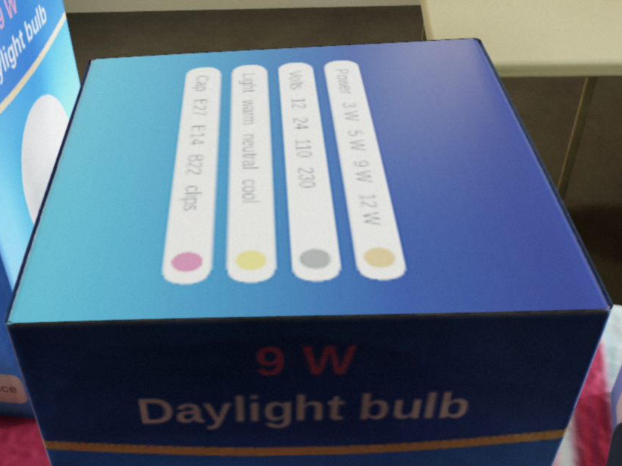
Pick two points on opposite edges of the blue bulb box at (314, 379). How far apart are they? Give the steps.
Physical size ≈ 6.7 cm
Edge pixels: (27, 394), (590, 365)
Apparent size = √((590 - 27)² + (394 - 365)²) = 564 px
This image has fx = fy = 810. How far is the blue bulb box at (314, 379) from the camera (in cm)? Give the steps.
Distance from the camera = focal length · physical size / apparent size = 810 · 6.7 / 564 = 9.6 cm
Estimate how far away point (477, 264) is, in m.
0.095
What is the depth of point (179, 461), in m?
0.108
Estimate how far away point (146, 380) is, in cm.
9.7
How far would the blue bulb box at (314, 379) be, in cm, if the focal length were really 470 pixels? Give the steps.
Distance from the camera = focal length · physical size / apparent size = 470 · 6.7 / 564 = 5.6 cm
